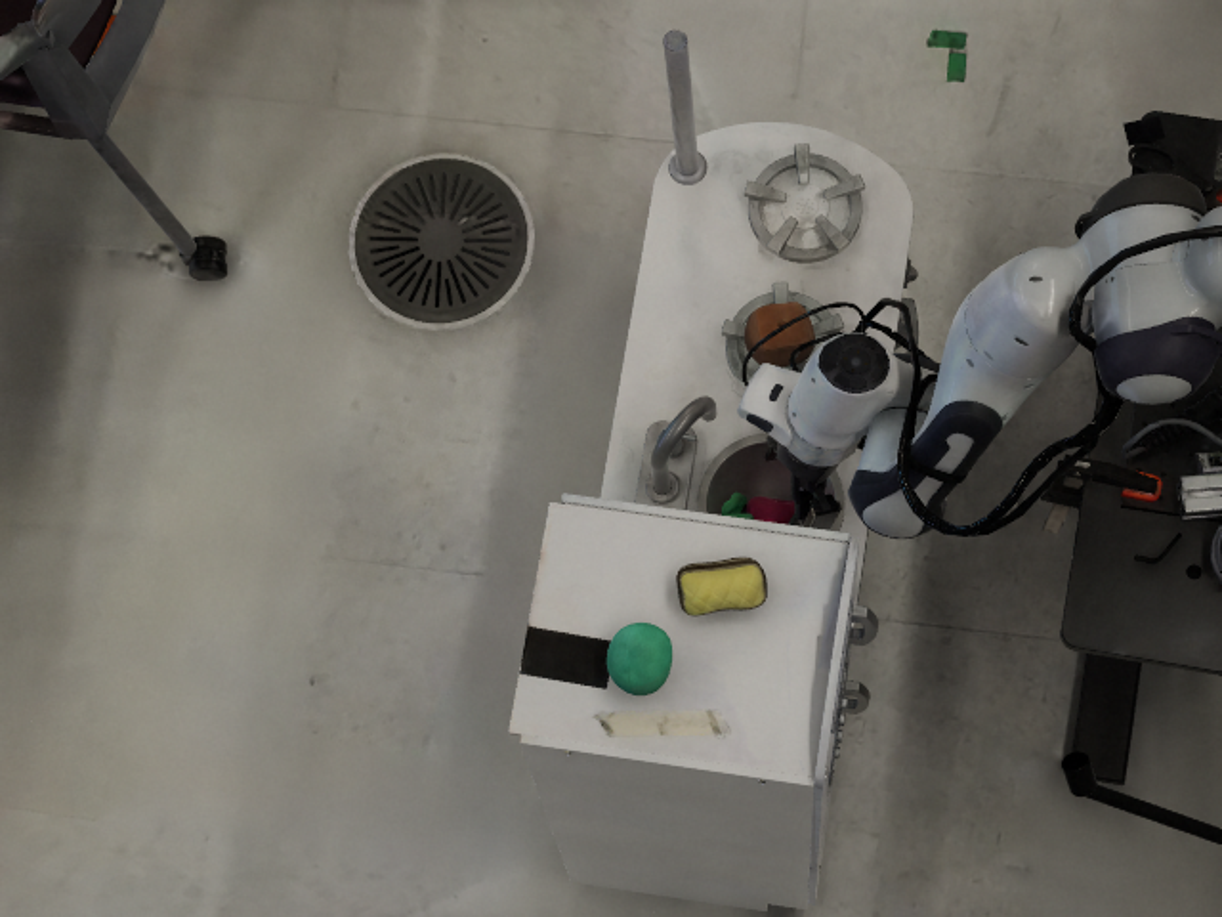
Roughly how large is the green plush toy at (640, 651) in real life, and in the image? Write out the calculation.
Physical size ≈ 7.0 cm
Edge pixels: (640, 622), (640, 694)
Apparent size = 694 - 622 = 72 px
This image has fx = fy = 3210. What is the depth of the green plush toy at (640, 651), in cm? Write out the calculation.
Depth = focal length × physical size / apparent size = 3210 × 7.0 / 72 = 312.1 cm
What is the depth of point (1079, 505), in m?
3.380
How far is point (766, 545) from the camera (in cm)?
318.8
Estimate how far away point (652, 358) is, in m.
3.651
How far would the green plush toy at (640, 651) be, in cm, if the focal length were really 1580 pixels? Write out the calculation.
Depth = focal length × physical size / apparent size = 1580 × 7.0 / 72 = 153.6 cm
